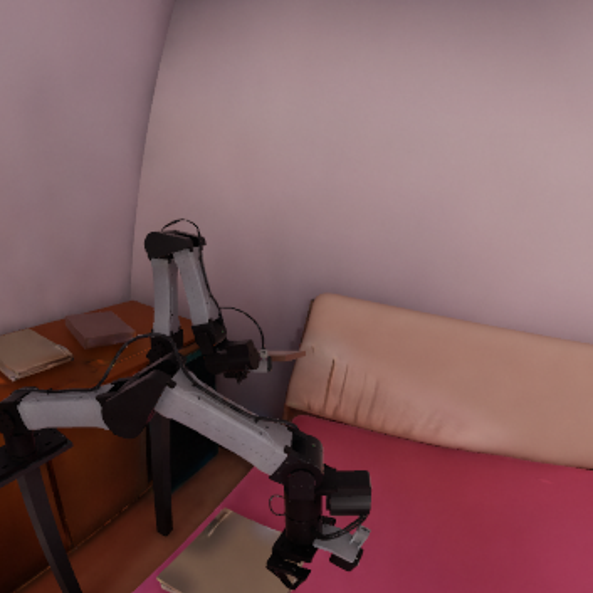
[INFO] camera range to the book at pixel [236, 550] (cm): 65.2
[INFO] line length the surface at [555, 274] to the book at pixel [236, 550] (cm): 129.0
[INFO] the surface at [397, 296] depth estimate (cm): 134.7
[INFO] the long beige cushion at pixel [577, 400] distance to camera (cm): 105.5
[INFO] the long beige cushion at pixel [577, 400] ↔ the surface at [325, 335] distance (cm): 96.1
